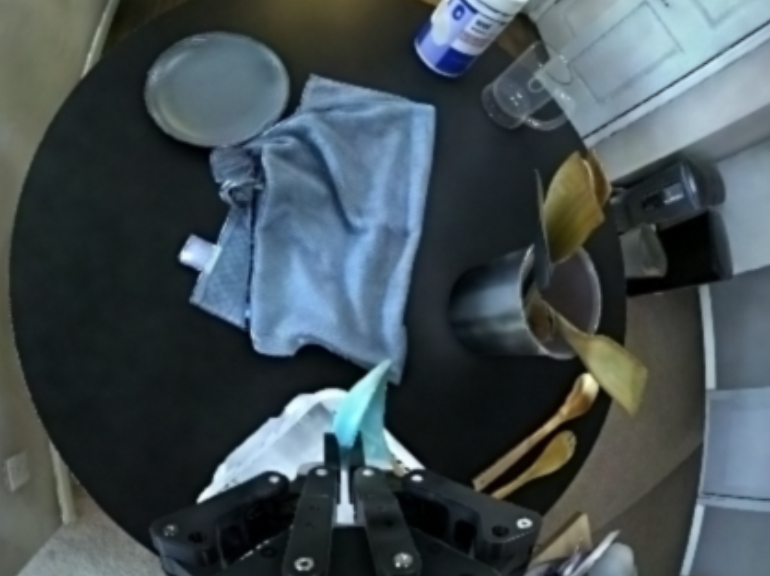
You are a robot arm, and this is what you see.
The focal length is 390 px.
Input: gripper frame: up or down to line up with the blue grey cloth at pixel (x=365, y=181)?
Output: Up.
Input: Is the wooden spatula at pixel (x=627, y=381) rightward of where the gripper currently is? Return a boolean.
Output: True
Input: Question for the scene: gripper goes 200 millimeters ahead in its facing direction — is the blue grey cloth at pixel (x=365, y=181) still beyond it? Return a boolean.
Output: True
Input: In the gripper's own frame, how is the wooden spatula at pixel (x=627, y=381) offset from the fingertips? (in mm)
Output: 275 millimeters right, 25 millimeters down and 99 millimeters forward.
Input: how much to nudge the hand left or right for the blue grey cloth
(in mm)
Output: 39 millimeters right.
